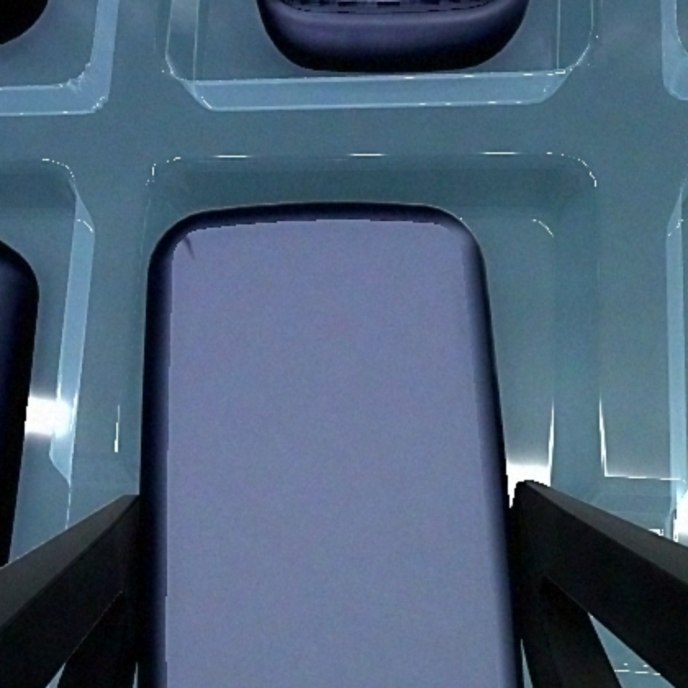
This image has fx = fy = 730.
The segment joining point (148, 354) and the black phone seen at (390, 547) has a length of 4.4 centimetres.
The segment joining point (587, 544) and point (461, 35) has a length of 9.6 centimetres.
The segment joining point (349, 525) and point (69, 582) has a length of 4.0 centimetres.
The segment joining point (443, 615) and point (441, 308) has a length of 4.3 centimetres.
